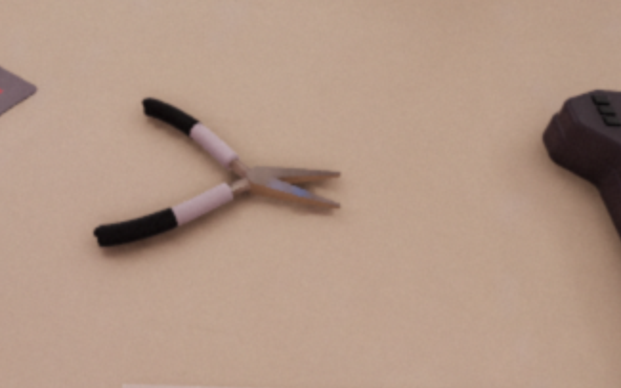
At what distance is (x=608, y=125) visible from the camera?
0.333 meters

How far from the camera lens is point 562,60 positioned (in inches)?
17.02

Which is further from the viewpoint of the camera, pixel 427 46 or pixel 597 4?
pixel 597 4

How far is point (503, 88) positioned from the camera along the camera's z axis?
402mm

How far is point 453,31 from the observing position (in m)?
0.443

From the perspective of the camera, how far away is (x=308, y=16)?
43.7 cm

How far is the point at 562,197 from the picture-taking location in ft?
1.117

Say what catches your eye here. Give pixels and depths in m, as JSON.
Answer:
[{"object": "pliers", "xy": [111, 234], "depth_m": 0.277}]

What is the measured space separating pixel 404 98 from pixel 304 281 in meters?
0.157

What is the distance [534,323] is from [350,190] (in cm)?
11.2

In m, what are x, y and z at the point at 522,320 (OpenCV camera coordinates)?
(0.099, 0.059, 0.284)

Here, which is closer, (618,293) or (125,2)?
(618,293)

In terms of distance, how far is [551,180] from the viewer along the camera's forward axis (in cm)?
34.9

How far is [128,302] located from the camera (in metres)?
0.266

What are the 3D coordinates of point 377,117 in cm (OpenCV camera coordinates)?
(4.1, -4.8, 36.9)

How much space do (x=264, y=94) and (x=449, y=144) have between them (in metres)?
0.118

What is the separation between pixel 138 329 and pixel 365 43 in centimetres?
26.0

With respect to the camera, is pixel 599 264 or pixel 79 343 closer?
pixel 79 343
